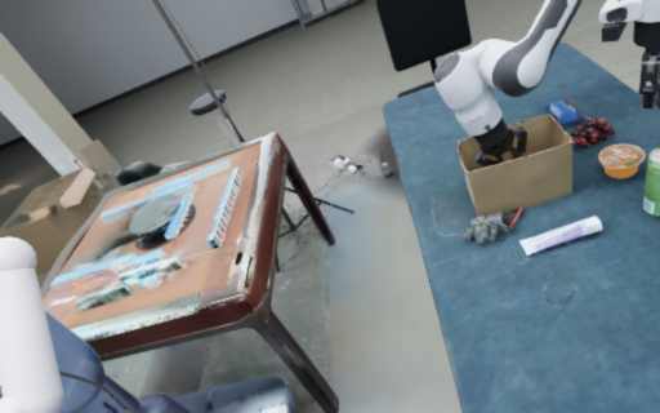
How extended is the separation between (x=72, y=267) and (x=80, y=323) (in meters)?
0.397

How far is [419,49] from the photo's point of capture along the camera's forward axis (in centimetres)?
228.3

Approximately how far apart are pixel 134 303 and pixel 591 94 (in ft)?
5.180

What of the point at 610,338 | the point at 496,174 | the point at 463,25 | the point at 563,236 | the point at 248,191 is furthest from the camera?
the point at 463,25

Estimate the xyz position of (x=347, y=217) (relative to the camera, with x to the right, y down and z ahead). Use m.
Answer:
(0.103, 0.065, 2.487)

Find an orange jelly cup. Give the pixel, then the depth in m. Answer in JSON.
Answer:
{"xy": [609, 171], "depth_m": 0.999}

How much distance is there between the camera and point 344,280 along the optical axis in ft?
6.948

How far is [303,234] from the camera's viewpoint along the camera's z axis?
2.522 metres

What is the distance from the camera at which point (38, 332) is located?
709 millimetres

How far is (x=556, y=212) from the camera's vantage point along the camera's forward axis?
39.28 inches

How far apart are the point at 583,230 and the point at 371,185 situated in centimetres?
176.7

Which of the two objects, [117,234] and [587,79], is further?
[117,234]

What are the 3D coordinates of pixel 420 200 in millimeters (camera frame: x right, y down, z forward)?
(262, -17, 1207)

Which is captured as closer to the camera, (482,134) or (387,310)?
(482,134)

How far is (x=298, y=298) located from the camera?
214.3 cm

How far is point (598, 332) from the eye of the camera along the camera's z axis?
76.1cm

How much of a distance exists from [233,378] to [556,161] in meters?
1.624

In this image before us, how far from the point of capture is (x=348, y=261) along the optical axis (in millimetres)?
2210

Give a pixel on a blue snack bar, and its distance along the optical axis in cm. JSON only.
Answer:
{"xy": [561, 106], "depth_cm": 122.6}
